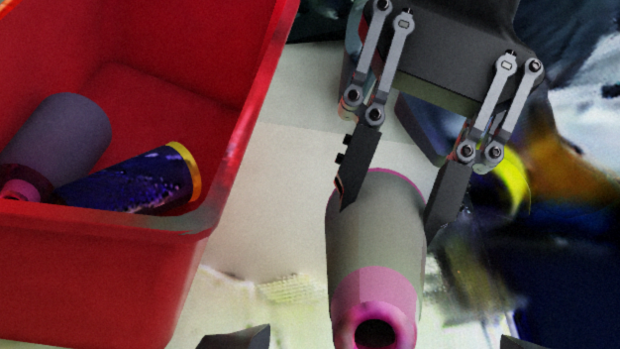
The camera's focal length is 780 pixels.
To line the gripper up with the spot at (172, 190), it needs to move 16 centimetres to the left.
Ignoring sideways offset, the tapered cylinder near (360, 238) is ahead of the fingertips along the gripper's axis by 7 centimetres.
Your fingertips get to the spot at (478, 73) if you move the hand 5 centimetres to the right, 8 centimetres up and 15 centimetres forward.
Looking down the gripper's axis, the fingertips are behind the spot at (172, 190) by 40 centimetres.
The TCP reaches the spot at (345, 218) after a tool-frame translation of 2 centimetres to the left, 2 centimetres up and 11 centimetres forward.
